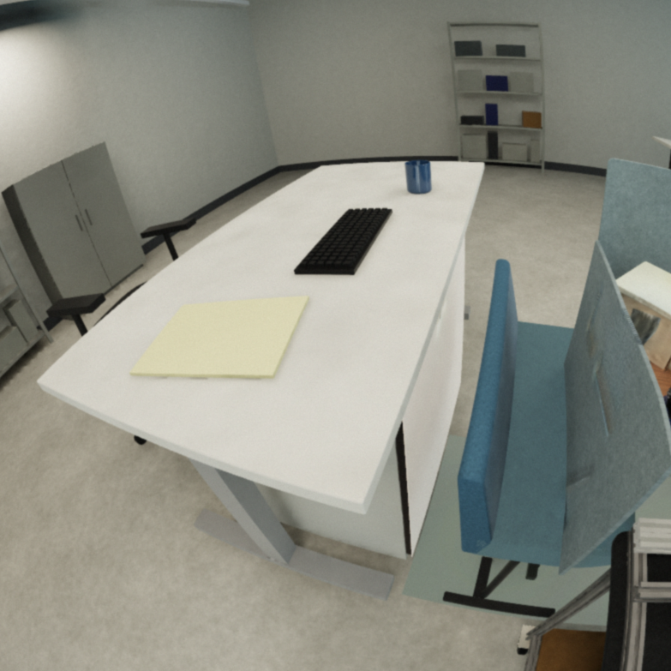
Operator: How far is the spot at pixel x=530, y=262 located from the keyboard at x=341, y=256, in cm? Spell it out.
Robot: one hundred eighty centimetres
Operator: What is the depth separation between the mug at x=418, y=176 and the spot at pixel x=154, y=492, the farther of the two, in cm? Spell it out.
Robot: seventeen centimetres
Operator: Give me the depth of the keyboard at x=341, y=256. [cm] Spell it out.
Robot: seventy-eight centimetres
